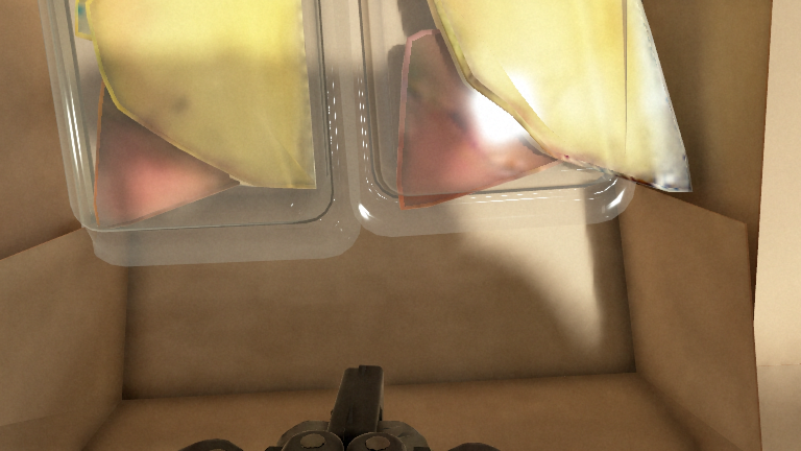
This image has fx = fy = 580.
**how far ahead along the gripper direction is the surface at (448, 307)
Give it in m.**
About 0.07 m

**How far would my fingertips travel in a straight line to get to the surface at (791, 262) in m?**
About 0.18 m

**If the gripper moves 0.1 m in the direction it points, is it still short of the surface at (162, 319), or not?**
No

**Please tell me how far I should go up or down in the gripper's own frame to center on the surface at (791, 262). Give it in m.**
Up 0.02 m

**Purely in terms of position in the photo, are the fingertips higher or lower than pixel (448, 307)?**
Lower

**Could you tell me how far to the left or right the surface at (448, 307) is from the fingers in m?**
Right 0.03 m

